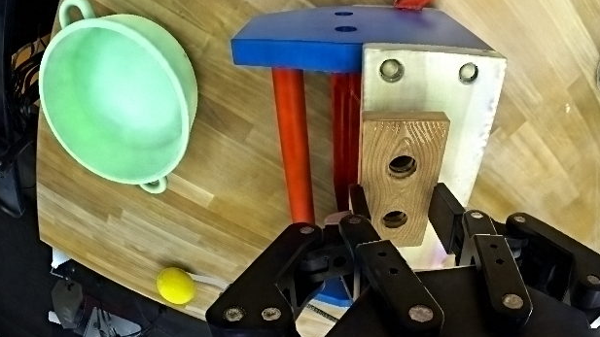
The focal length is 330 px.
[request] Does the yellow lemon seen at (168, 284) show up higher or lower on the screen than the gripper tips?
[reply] lower
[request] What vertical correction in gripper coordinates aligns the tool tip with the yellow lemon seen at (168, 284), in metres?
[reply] down: 0.215 m
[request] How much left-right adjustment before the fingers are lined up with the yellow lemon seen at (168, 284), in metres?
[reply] left: 0.266 m
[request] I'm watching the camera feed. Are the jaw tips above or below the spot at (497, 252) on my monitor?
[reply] above
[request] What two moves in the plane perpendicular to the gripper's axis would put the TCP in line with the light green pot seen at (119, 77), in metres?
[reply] left: 0.233 m and up: 0.070 m
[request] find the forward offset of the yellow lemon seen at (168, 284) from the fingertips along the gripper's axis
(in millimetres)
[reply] 175 mm
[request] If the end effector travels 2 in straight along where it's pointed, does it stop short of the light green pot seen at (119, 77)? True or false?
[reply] true
